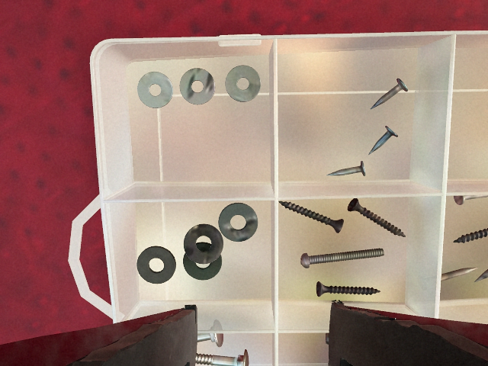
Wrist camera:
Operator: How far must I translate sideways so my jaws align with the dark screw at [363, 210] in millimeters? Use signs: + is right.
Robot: 44
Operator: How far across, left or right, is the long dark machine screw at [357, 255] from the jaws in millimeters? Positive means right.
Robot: 43
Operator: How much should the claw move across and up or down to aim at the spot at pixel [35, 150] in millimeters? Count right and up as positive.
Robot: [-91, 37]
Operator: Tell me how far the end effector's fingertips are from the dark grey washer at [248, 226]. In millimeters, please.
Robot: 69
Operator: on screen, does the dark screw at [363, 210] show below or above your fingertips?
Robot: above
